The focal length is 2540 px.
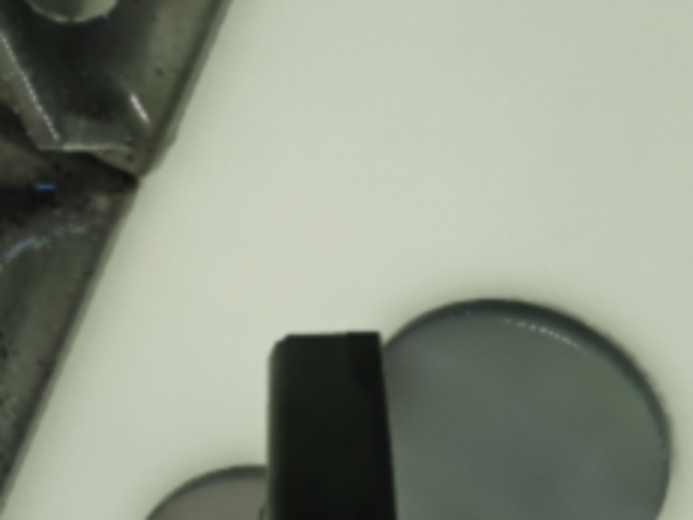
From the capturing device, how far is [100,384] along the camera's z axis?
54.7 cm

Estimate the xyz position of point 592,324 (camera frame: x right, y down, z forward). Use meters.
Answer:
(0.049, 0.013, 0.503)

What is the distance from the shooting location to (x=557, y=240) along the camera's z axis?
0.496 metres

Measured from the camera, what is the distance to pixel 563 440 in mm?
510

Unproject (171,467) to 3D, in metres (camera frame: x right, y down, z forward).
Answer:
(-0.038, 0.045, 0.553)

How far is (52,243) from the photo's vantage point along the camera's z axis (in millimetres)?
522

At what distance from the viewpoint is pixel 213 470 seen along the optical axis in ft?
1.802

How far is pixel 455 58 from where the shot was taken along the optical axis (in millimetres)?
484

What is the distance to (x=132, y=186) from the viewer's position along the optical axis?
51.5cm

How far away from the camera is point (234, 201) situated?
1.688ft

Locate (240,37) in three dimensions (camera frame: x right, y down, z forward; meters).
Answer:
(-0.021, -0.043, 0.495)

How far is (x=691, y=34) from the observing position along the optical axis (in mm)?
467
